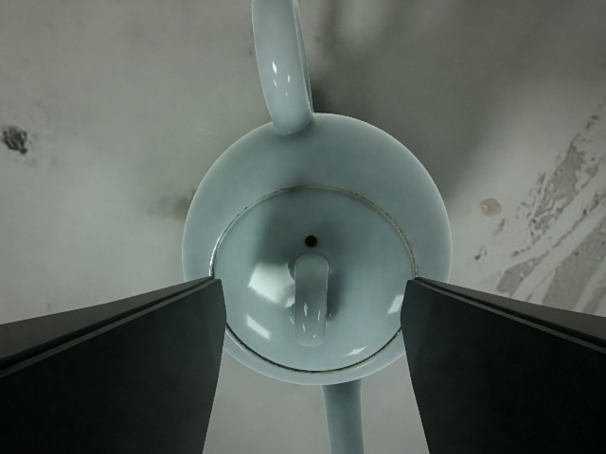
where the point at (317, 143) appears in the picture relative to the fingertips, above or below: above
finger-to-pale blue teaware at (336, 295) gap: 16 millimeters
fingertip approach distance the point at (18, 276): 72 millimeters
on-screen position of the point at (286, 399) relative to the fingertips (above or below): below
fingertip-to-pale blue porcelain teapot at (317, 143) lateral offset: 1 millimeter to the right
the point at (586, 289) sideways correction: 110 millimeters to the right
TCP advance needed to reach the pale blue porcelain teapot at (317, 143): 32 millimeters
